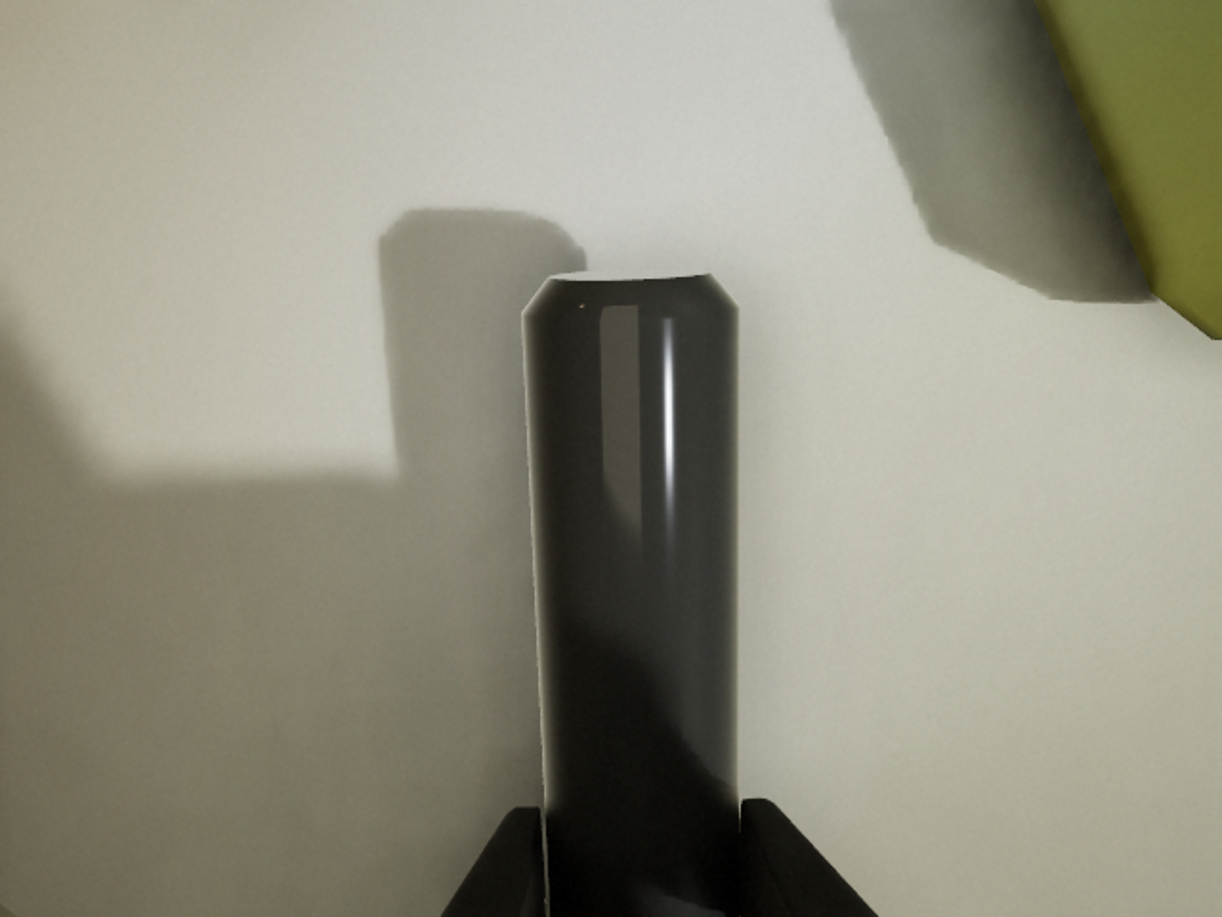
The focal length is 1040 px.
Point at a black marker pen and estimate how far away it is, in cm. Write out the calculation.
Location: (655, 551)
Opposite edges: (534, 593), (738, 593)
Apparent size = 738 − 534 = 204 px
Real size ≈ 1.8 cm
Depth = focal length × real size ÷ apparent size = 1040 × 1.8 ÷ 204 = 9.2 cm
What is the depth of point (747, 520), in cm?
12.1
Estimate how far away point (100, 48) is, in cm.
10.9
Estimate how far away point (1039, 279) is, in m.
0.115
